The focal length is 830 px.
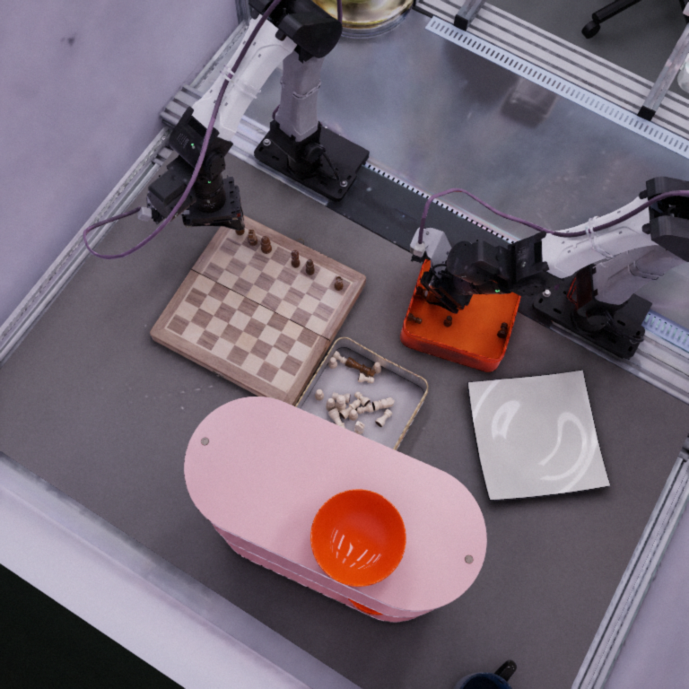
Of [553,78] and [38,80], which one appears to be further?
[553,78]

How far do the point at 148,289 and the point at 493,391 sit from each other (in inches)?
25.89

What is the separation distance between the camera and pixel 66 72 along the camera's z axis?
134.7 cm

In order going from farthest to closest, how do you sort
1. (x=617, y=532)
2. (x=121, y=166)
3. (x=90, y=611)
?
(x=121, y=166)
(x=617, y=532)
(x=90, y=611)

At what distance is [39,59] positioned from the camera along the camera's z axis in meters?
1.272

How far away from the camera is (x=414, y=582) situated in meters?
1.008

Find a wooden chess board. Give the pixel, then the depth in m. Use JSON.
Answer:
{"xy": [251, 330], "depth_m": 1.479}

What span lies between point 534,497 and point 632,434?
0.721ft

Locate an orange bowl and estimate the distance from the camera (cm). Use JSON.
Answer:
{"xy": [356, 549], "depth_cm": 101.2}

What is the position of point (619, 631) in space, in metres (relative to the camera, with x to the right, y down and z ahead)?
(0.458, 0.477, 1.376)

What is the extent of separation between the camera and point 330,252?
1568mm

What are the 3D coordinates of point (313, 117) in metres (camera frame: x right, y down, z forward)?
(-0.054, -0.394, 1.439)

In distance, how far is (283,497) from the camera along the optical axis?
1.041m

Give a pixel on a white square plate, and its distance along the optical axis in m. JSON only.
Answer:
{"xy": [530, 432], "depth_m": 1.444}

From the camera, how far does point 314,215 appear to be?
1.595 meters

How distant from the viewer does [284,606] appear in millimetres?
1340

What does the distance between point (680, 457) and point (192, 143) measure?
3.226 ft

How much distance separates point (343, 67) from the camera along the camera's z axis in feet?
5.653

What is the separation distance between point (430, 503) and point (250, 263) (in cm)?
66.1

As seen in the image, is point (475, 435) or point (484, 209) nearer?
point (475, 435)
